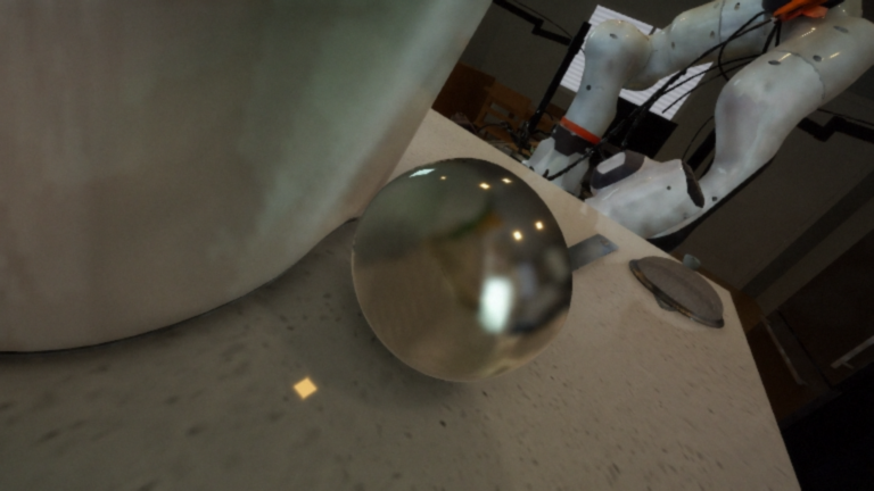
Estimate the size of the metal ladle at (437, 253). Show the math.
Real size: about 6.1 cm
Endpoints: (367, 204), (557, 336)
Apparent size = sqrt((557 - 367)^2 + (336 - 204)^2) = 231 px
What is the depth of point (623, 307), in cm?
22.4
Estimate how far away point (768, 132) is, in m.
0.507
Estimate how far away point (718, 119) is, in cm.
55.9
